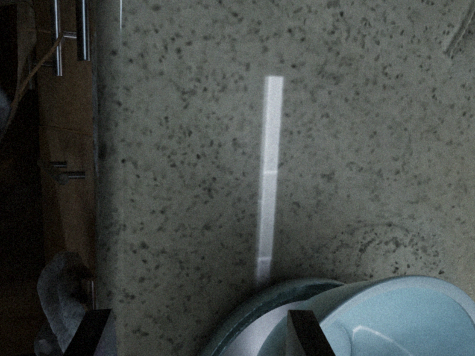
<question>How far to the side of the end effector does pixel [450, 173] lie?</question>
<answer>0.199 meters to the right</answer>
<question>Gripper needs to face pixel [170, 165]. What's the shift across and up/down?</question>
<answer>0.019 meters to the left, 0.028 meters up</answer>
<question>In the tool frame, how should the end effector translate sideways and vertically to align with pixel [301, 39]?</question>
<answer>0.064 meters to the right, 0.103 meters up</answer>
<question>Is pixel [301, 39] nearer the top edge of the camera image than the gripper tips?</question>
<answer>yes</answer>
